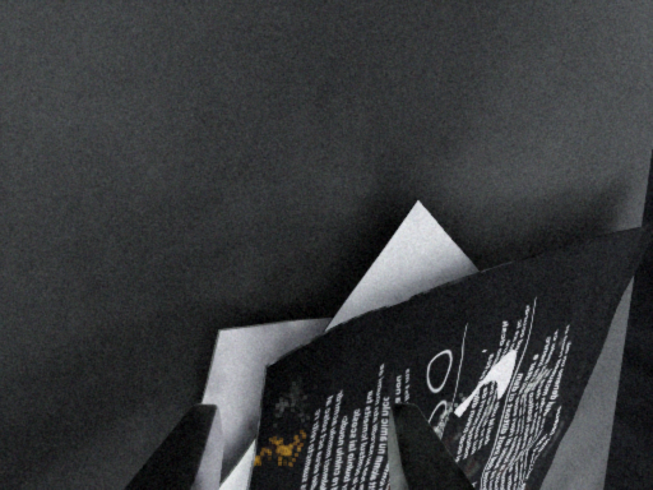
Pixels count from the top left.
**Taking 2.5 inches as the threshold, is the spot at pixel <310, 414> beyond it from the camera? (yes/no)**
yes

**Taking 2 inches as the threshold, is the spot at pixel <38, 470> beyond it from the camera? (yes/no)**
yes

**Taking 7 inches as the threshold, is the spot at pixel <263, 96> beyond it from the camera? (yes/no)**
no

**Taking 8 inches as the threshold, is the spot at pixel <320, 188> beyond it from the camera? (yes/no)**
no

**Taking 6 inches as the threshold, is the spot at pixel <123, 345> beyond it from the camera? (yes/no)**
no

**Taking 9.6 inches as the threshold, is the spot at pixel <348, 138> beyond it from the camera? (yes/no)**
no

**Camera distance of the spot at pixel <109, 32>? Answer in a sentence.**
From the look of it, the spot at pixel <109, 32> is 2.7 inches from the camera.

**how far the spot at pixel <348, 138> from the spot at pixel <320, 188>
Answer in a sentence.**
The straight-line distance between the spot at pixel <348, 138> and the spot at pixel <320, 188> is 0.4 inches.

